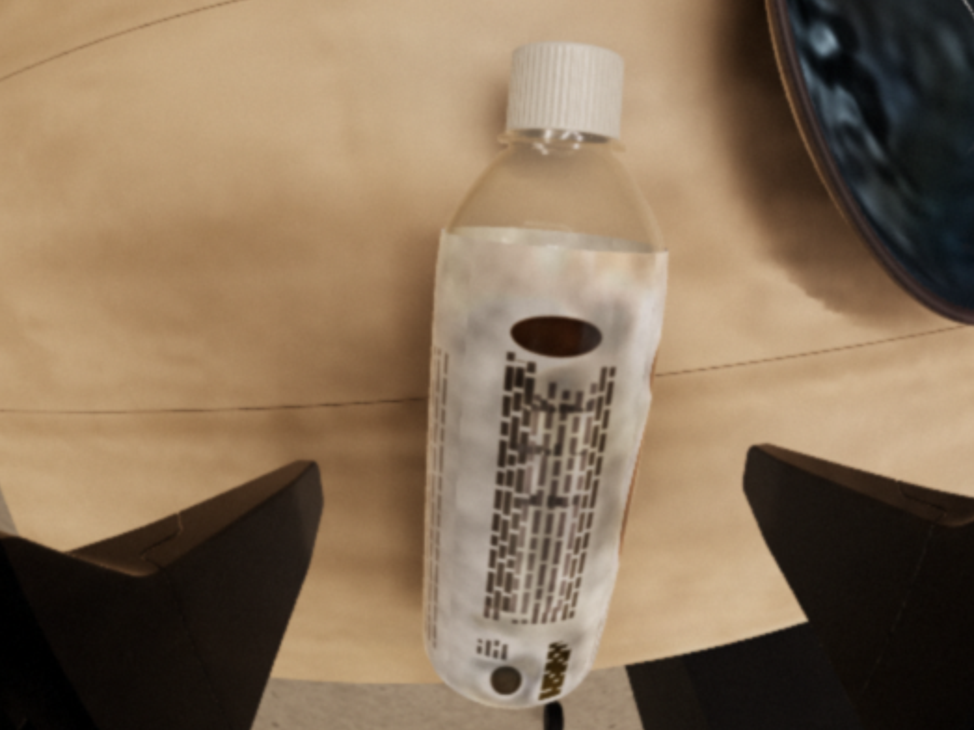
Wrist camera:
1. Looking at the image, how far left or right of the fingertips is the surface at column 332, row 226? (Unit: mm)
Left: 62 millimeters.
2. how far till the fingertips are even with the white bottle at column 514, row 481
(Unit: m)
0.028 meters.
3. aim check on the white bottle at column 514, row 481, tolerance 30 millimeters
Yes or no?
Yes.
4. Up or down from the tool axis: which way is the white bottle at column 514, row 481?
Down.
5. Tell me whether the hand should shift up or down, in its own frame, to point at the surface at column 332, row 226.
Up.
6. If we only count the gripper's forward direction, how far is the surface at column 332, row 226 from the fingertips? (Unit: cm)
9.1 centimeters.
